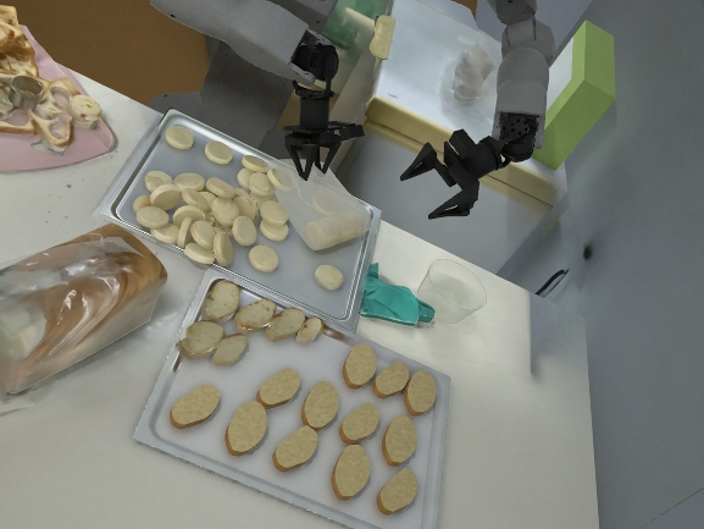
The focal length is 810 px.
(1) In terms of distance to the camera, which is greater: the spot at 380,161 or the baguette slice at 208,331?
Solution: The spot at 380,161
(2) Tell me the distance from the camera to the clear container at 453,282.
Solution: 1.58 metres
(3) How much distance separates the camera from the spot at 499,99?
Solution: 1.50 metres
